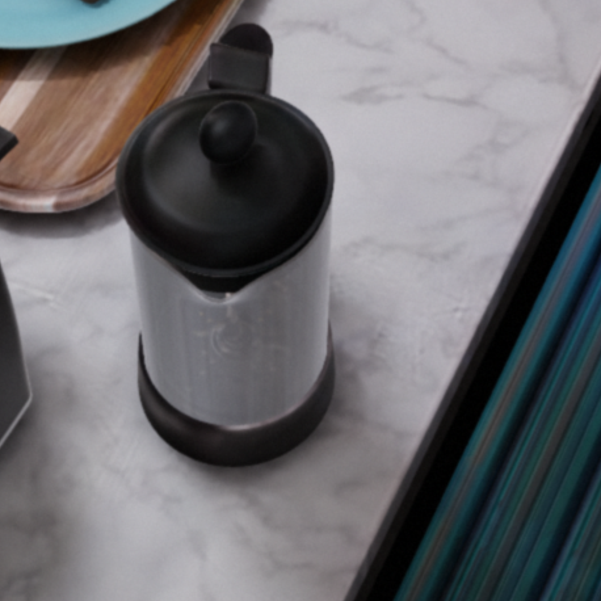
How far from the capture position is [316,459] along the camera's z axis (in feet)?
3.516

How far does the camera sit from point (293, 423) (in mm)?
1053

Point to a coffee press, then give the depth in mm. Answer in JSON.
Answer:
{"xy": [274, 364], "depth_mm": 995}

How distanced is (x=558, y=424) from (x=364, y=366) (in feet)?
0.348

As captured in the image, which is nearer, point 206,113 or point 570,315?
point 206,113

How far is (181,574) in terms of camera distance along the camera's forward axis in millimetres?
1040

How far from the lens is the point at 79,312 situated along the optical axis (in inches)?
43.99

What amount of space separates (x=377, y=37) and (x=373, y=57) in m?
0.014

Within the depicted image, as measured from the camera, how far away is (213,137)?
896 millimetres

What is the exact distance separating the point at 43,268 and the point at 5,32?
0.143 meters

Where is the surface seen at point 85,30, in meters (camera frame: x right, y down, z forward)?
(-0.120, -0.151, 1.167)

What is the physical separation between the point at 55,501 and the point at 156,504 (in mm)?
52

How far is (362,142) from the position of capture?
117.2 cm

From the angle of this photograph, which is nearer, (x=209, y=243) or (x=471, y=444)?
(x=209, y=243)

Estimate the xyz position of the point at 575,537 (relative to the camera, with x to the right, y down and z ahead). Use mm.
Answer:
(141, 121, 1067)

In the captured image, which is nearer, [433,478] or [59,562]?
[59,562]

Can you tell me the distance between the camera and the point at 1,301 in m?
0.984

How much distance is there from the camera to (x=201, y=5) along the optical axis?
1202mm
